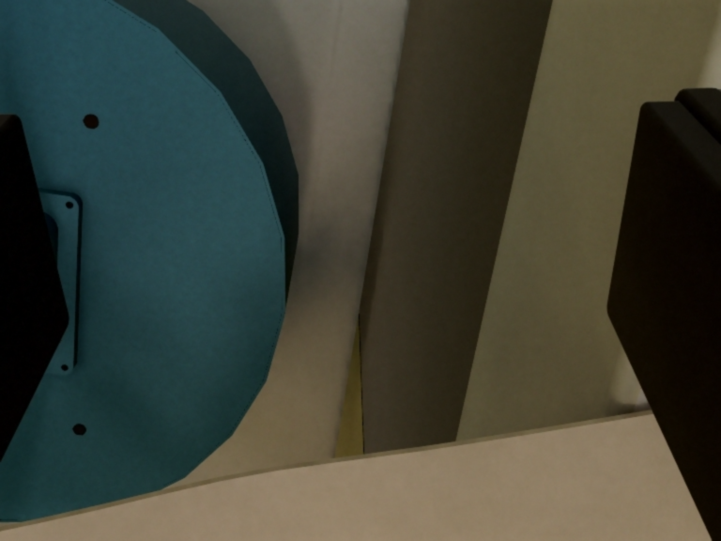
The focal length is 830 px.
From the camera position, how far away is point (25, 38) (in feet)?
2.249

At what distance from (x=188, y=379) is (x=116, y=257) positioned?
0.137 metres

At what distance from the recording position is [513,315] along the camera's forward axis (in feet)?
0.607

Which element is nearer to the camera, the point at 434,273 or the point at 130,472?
the point at 434,273

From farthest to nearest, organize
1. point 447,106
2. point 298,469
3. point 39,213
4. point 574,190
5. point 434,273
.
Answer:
point 447,106, point 434,273, point 574,190, point 298,469, point 39,213

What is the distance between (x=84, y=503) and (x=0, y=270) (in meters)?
0.858

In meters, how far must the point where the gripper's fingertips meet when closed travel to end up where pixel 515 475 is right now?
0.063

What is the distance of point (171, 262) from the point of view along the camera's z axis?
758 mm

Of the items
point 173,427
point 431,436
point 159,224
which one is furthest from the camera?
point 173,427

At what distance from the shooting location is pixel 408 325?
0.528 m

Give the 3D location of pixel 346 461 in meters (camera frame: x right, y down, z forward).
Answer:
(-0.002, 0.028, 0.122)

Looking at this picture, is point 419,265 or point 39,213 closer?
point 39,213

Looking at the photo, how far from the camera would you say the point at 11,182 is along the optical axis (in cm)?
7.0

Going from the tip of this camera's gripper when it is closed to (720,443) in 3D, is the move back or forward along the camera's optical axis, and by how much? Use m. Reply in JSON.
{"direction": "back", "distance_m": 0.021}

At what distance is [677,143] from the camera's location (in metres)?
0.064

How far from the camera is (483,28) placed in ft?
1.328

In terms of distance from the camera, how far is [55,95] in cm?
70.2

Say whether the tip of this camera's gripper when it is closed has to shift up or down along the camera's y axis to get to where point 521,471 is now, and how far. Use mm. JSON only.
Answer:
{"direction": "down", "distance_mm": 35}

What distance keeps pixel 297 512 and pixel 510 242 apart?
9.5 centimetres

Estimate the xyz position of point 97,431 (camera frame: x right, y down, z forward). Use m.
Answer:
(-0.260, 0.159, 0.820)

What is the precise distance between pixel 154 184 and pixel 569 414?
2.092ft

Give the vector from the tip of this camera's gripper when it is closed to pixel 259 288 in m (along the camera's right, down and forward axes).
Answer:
(-0.091, 0.022, 0.690)

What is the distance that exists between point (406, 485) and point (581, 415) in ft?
0.106

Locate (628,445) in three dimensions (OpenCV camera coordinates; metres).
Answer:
(0.039, 0.026, 0.122)

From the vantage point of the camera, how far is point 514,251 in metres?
0.192

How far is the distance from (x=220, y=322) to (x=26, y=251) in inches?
28.21
